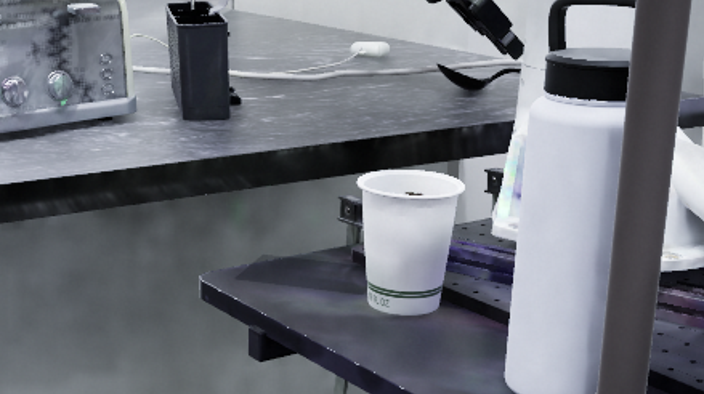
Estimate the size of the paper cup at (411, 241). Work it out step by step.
Real size ≈ 13.2 cm
Endpoints: (411, 169), (411, 315)
Size in the image = 315 - 169 = 146 px
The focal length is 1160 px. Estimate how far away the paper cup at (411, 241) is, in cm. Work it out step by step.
Distance from the camera = focal length · real size / size in the image = 1160 · 13.2 / 146 = 104.9 cm
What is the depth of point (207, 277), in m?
1.091
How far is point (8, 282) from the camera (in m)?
1.687
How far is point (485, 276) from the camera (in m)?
1.032
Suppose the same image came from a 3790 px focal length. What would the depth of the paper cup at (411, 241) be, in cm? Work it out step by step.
Distance from the camera = focal length · real size / size in the image = 3790 · 13.2 / 146 = 342.7 cm
